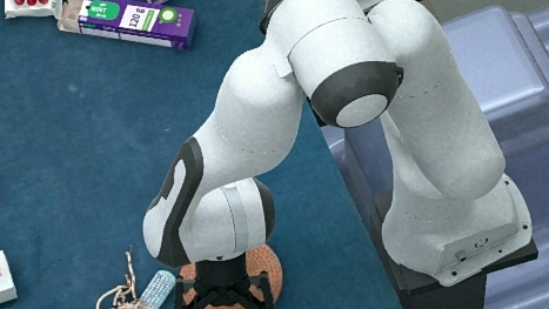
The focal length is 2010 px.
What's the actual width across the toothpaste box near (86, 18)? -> 0.07m
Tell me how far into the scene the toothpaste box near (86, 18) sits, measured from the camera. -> 3.27m
